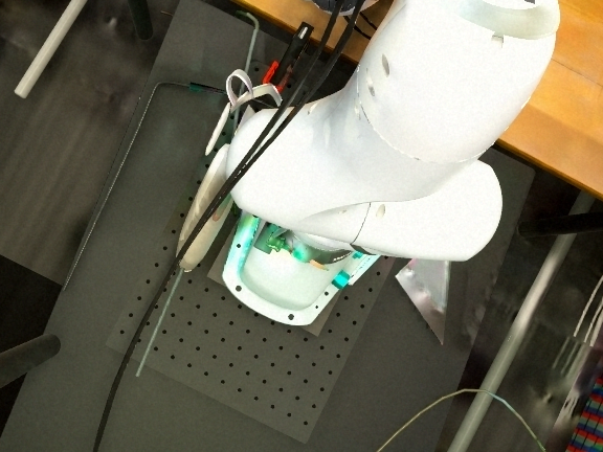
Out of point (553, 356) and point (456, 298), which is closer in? Should be point (456, 298).
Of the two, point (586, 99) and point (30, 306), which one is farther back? My answer is point (30, 306).
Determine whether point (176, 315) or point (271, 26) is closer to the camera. Point (176, 315), I think.
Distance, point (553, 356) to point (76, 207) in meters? About 1.19 metres.
